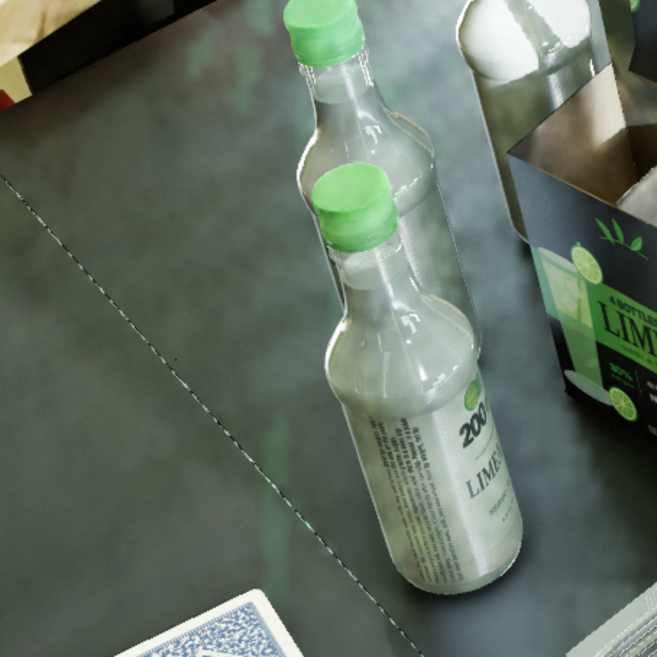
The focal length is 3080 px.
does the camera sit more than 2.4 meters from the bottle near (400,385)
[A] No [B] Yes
[A]
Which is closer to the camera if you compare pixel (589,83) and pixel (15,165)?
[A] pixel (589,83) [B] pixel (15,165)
[A]
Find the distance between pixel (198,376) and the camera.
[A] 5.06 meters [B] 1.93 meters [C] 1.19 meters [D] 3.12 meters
[C]
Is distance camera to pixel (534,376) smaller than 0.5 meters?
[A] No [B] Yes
[A]
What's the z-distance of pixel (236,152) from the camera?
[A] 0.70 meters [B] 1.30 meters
[B]
